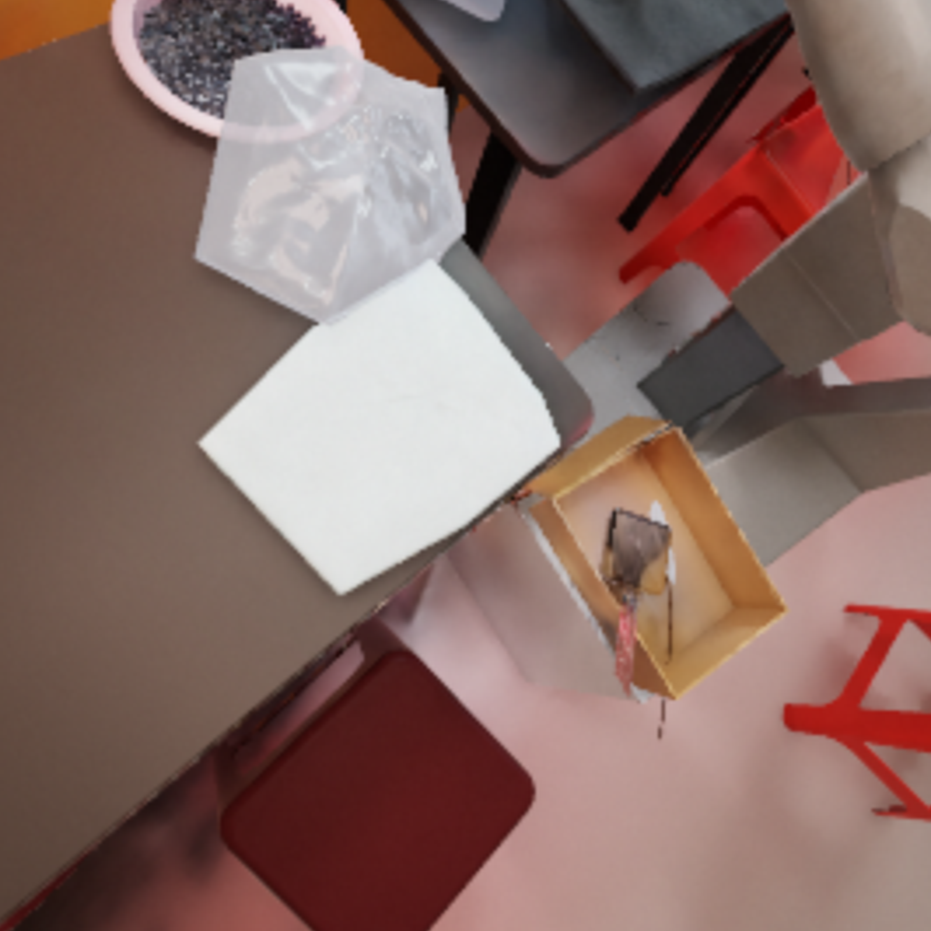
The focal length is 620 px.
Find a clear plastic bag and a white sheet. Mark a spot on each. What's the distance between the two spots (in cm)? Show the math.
Clear plastic bag: at (295, 176), depth ≈ 48.7 cm
White sheet: at (404, 435), depth ≈ 50.1 cm
Difference across the image ≈ 21.6 cm
Depth difference = 50.1 − 48.7 = 1.4 cm
Distance = √(difference across the image² + depth difference²) = √(21.6² + 1.4²) = 21.6 cm
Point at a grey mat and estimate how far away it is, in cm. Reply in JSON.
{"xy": [684, 26], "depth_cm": 68.4}
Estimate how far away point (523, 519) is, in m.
0.818
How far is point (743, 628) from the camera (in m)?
0.806
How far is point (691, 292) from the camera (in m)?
1.259
